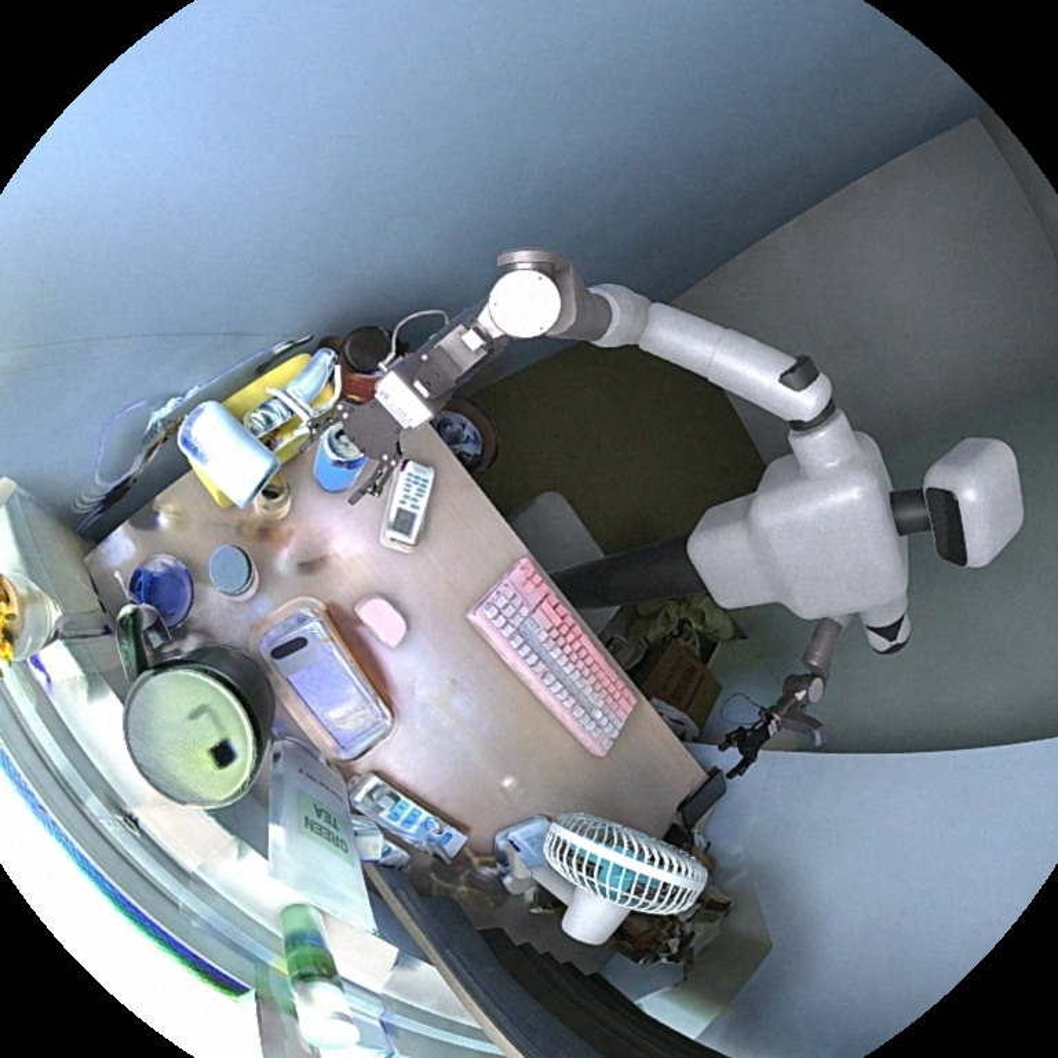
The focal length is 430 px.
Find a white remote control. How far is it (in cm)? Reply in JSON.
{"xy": [411, 477], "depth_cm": 61.8}
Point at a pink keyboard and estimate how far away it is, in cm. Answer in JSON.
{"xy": [542, 620], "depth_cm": 67.5}
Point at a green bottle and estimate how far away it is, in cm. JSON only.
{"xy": [302, 940], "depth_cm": 22.6}
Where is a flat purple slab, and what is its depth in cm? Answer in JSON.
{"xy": [321, 660], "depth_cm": 47.8}
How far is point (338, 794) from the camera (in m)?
0.422
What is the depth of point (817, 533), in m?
0.531
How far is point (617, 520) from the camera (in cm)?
192.4
